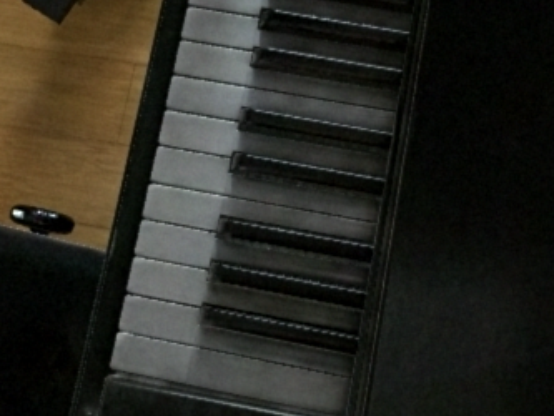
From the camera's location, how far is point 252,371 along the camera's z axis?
48.2cm

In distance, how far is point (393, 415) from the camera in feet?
1.28

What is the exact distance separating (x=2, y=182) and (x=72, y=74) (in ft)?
0.70

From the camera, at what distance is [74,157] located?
129.7 cm

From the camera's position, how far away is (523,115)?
0.37 metres

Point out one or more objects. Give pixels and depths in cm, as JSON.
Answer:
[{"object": "white key", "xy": [142, 272], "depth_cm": 49.3}]

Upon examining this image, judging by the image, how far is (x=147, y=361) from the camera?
485 mm

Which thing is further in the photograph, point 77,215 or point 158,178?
point 77,215

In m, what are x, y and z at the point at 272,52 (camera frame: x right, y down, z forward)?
(-0.003, -0.097, 0.499)

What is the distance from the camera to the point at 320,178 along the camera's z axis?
48.7 centimetres

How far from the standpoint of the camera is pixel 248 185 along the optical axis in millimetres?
499

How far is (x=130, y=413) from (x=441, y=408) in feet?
0.64

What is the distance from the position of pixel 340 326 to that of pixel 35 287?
1.259 feet

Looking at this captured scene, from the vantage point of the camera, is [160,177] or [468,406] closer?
[468,406]

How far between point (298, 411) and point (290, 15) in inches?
9.57

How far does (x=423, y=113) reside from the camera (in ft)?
1.37

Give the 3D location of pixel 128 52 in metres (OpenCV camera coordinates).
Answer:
(-0.246, -0.259, 1.318)

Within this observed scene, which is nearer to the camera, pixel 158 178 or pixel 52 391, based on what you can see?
pixel 158 178
